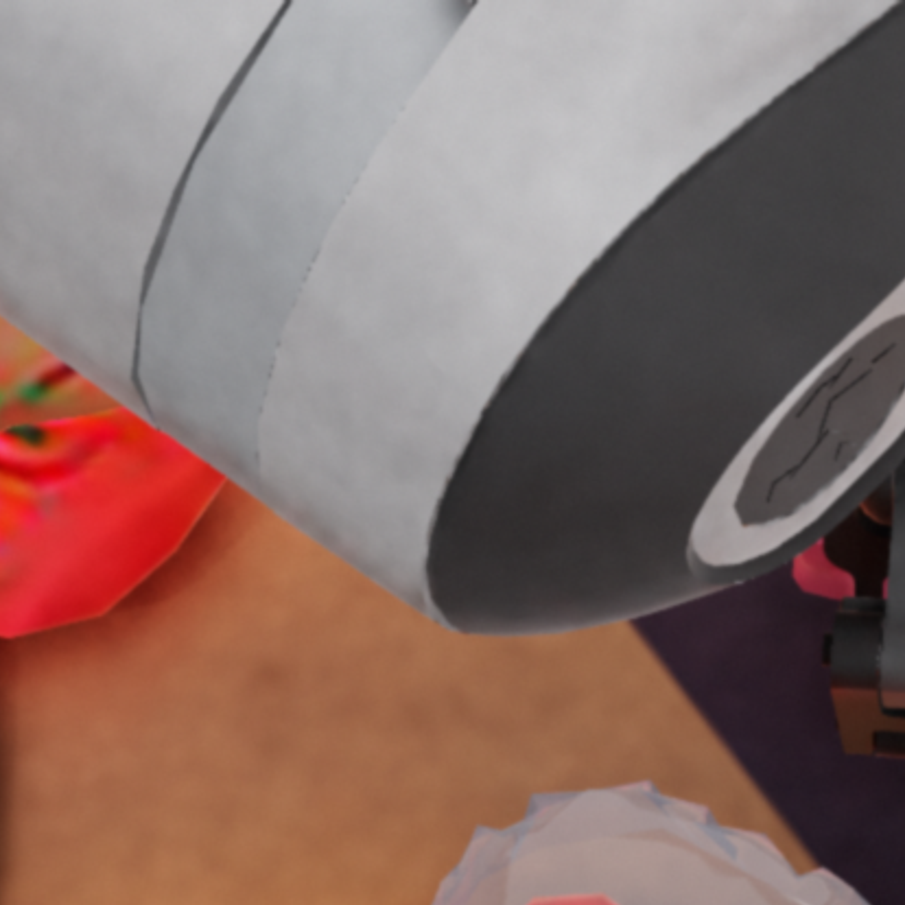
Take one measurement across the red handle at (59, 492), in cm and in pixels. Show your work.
True size: about 3.5 cm
Edge pixels: (43, 422), (90, 618)
Size in the image = sqrt((90 - 43)^2 + (618 - 422)^2) = 202 px
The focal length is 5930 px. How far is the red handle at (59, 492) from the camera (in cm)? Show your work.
Depth = focal length * true size / size in the image = 5930 * 3.5 / 202 = 102.7 cm
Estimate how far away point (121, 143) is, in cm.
69.0
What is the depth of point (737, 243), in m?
0.678
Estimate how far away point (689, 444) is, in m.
0.685
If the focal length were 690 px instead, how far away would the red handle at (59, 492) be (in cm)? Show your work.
Depth = focal length * true size / size in the image = 690 * 3.5 / 202 = 12.0 cm
